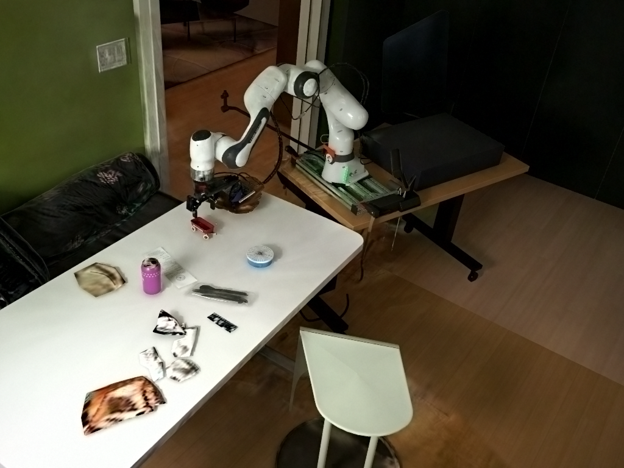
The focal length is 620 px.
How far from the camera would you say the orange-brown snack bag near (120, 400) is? 1.77 m.
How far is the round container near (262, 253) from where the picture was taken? 2.37 m.
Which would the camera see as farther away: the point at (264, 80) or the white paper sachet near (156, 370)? The point at (264, 80).
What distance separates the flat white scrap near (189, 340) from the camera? 2.00 m.
